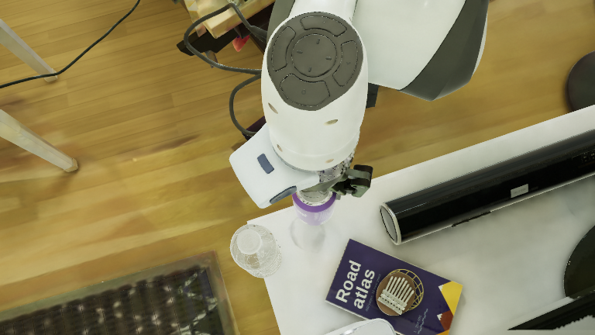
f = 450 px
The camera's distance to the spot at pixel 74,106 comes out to 1.606 m.
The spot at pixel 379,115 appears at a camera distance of 1.548 m.
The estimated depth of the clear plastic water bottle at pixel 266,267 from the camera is 0.640 m.
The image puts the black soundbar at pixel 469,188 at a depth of 0.699 m.
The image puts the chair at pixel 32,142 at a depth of 1.288 m.
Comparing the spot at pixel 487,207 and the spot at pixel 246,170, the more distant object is the spot at pixel 487,207.
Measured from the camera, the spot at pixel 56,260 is 1.441 m away.
